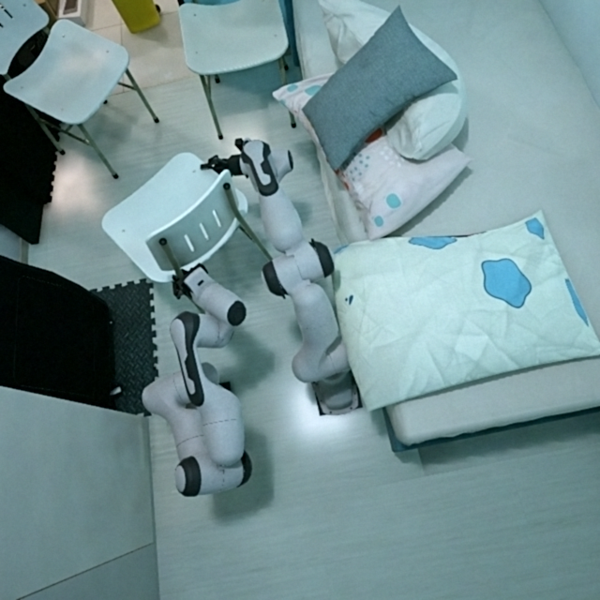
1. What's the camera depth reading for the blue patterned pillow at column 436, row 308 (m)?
1.22 m, roughly.
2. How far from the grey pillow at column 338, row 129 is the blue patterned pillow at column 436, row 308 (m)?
About 0.62 m.
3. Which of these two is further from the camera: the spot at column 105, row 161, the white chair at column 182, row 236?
The spot at column 105, row 161 is deeper.
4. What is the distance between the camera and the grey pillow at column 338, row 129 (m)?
Estimated at 1.36 m.
